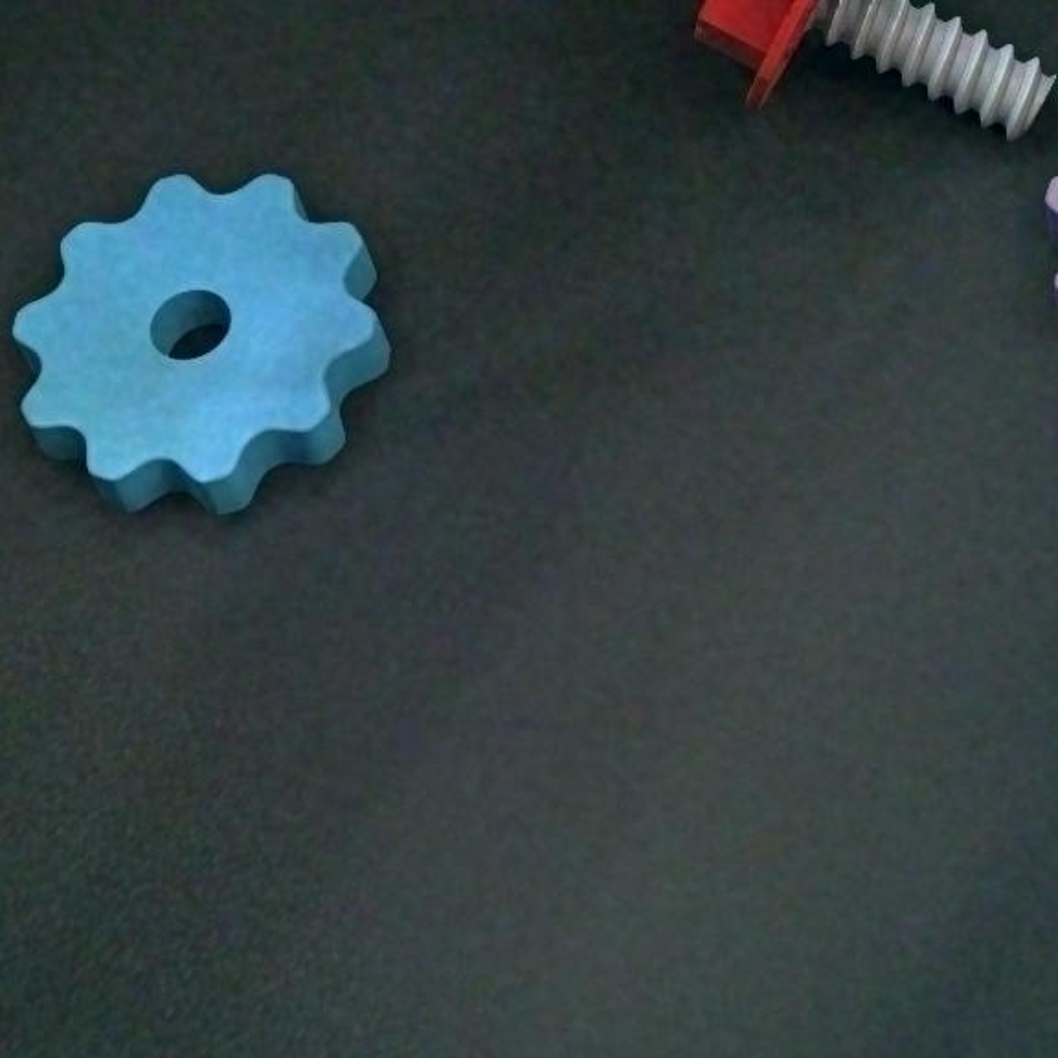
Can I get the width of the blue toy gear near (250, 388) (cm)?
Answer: The blue toy gear near (250, 388) has a width of 5.3 centimeters.
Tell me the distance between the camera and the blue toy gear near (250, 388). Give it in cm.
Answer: In this image, the depth of the blue toy gear near (250, 388) is roughly 51.4 centimeters.
